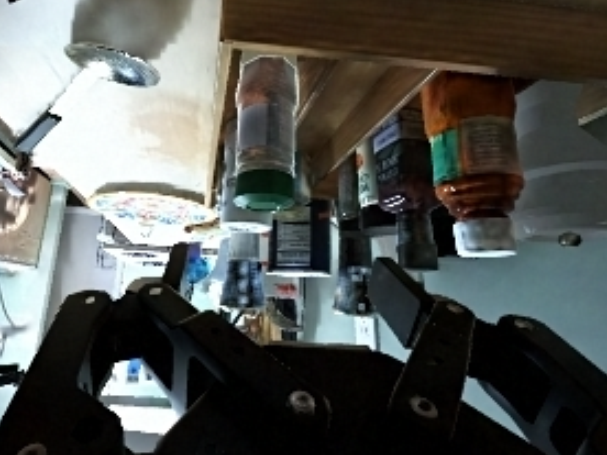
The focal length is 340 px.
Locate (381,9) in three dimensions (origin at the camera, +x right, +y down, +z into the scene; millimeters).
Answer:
(39, -128, 206)

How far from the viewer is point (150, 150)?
40.8 centimetres

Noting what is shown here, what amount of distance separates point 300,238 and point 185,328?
0.363m

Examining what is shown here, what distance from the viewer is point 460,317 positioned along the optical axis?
0.126 m

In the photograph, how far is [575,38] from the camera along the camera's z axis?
0.243 meters

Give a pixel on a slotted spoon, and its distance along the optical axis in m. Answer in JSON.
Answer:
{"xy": [146, 80], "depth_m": 0.239}

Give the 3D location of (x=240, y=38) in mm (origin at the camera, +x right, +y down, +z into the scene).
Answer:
(-38, -103, 174)

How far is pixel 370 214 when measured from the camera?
0.326 meters

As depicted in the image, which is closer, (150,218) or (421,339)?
(421,339)

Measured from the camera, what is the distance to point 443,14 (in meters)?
0.218

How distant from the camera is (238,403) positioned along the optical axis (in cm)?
7.6

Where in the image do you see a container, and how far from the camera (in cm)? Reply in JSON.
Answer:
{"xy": [262, 119], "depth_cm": 21.4}

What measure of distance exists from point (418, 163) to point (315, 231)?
0.192 metres

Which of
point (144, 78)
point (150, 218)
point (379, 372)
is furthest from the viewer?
point (150, 218)

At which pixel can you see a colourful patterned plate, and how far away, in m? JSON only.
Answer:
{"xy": [126, 207], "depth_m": 0.661}

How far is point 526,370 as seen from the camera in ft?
0.452

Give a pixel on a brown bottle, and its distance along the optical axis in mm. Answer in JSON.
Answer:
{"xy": [487, 113], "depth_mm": 229}

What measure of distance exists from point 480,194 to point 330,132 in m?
0.186

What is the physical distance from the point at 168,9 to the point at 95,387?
228 millimetres

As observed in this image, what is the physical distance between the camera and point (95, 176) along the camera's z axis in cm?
49.3

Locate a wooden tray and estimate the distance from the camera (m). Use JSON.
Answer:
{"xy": [348, 40], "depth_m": 0.194}
